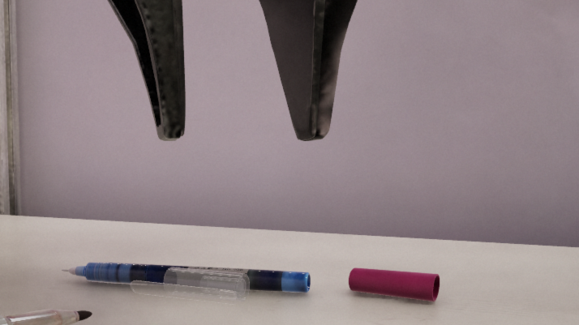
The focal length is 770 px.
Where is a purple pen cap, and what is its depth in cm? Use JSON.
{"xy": [430, 292], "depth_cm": 33.1}
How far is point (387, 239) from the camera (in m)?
0.62
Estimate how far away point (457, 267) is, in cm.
45.3
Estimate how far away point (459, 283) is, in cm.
39.4
